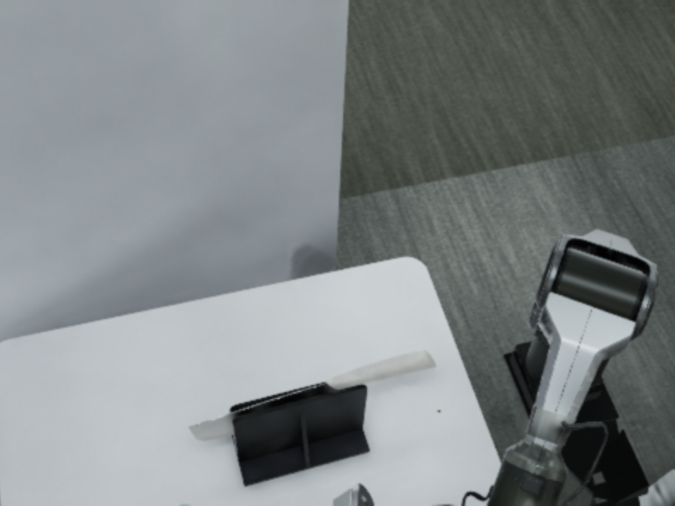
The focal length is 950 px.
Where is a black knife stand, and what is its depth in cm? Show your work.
Position in the image: (343, 411)
Opposite edges: (236, 452), (364, 418)
Span in the image = √((364 − 236)² + (452 − 418)²) = 132 px
True span ≈ 15.9 cm
Distance from the camera = focal length × true span ÷ span in the image = 950 × 15.9 ÷ 132 = 114.4 cm
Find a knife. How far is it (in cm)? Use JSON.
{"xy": [383, 371], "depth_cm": 108.9}
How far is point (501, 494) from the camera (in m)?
0.811
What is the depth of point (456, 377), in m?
1.257
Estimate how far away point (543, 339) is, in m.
1.143
